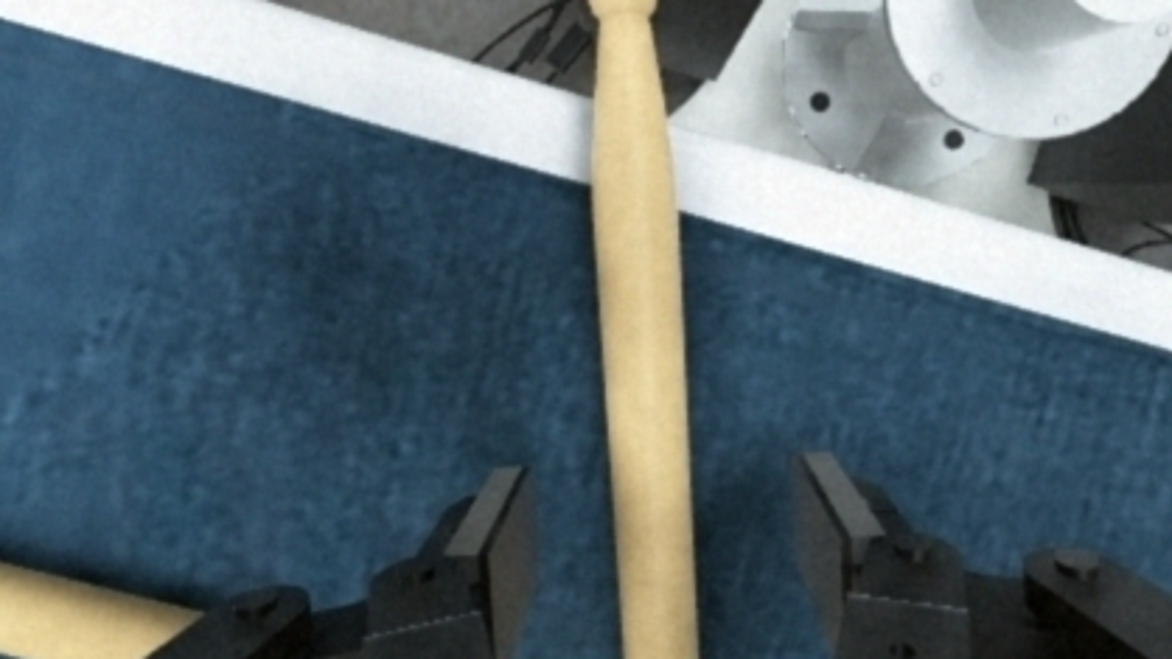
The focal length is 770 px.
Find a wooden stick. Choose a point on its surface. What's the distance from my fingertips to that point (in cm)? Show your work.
Where the fingertips would meet: at (665, 520), depth ≈ 14.3 cm
Wooden stick: at (640, 447), depth ≈ 14.8 cm
Forward = object depth - fingertip depth = 14.8 - 14.3 = 0.5 cm
Right of the fingertips ≈ -0.5 cm
Down from the fingertips ≈ -1.2 cm
Total distance = √(forward² + right² + down²) = √(0.5² + (-0.5)² + (-1.2)²) = 1.4 cm
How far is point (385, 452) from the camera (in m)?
0.165
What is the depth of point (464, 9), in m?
0.871
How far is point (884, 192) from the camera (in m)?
0.168
